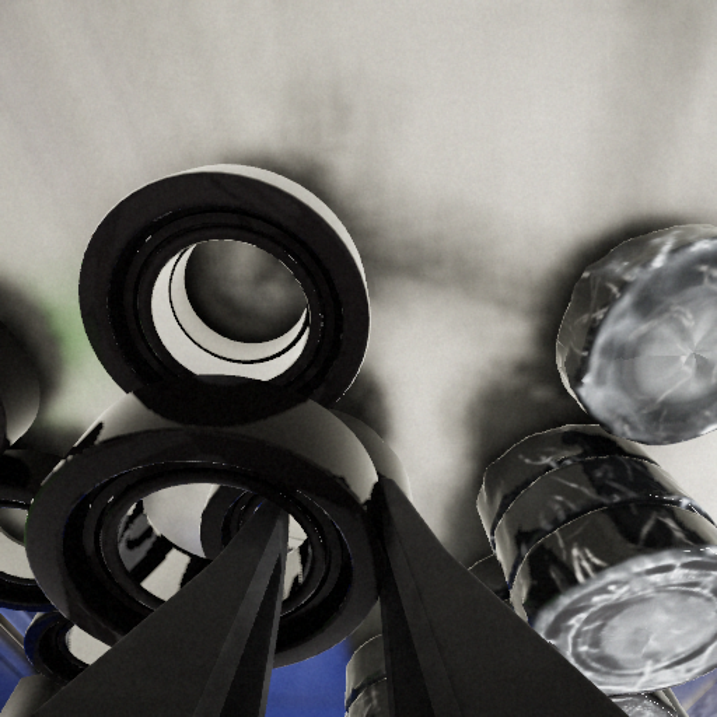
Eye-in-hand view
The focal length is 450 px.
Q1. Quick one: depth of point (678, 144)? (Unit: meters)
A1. It's roughly 0.139 m from the lens.

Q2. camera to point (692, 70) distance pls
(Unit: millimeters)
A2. I'd estimate 130 mm.

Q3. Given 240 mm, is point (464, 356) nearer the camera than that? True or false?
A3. True

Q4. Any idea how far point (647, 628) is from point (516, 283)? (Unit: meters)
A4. It comes to 0.120 m.

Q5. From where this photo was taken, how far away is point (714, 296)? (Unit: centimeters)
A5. 13.8 cm, roughly.

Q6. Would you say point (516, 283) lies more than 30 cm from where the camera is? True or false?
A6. False

